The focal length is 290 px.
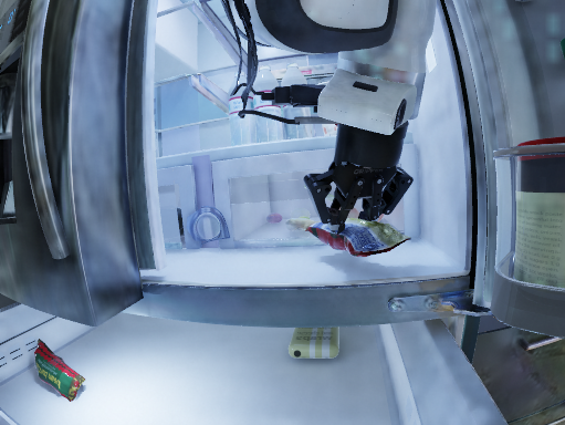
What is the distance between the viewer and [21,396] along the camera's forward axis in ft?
0.963

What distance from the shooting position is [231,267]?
0.437 metres

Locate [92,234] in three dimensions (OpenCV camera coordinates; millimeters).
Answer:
(-219, 25, 289)

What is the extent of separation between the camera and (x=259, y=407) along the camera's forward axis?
0.363 metres

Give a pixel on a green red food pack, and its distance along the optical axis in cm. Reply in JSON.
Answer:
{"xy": [53, 369], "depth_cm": 34.5}

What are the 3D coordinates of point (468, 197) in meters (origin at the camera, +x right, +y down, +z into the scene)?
(0.217, -0.017, 0.296)

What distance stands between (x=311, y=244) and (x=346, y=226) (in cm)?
17.9

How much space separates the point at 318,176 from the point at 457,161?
17.9cm

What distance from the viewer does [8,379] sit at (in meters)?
0.325

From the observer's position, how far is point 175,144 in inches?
40.73

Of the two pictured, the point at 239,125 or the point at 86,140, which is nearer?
the point at 86,140

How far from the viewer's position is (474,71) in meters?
0.229

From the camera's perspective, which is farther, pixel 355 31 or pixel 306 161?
pixel 306 161

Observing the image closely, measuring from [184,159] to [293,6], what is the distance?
47.5 centimetres

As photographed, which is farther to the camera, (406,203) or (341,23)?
(406,203)

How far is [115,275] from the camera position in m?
0.323

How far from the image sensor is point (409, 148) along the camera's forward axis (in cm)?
48.0

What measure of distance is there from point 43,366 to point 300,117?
580 millimetres
